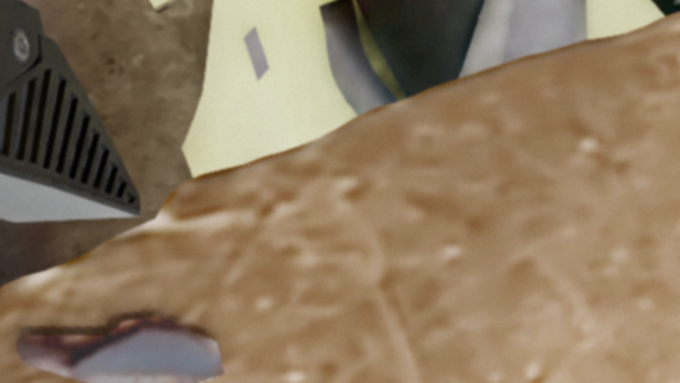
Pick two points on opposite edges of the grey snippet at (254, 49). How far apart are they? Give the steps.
True size ≈ 4.3 cm
Endpoints: (249, 32), (263, 73)
Size in the image = sqrt((263 - 249)^2 + (73 - 32)^2) = 43 px
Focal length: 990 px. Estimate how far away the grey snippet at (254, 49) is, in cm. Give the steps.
Distance from the camera = focal length * true size / size in the image = 990 * 4.3 / 43 = 99.0 cm
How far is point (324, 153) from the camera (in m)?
0.268
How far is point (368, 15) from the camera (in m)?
0.943
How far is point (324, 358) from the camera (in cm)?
26.3
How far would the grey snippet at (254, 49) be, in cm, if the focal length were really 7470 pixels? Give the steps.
Distance from the camera = focal length * true size / size in the image = 7470 * 4.3 / 43 = 747.0 cm
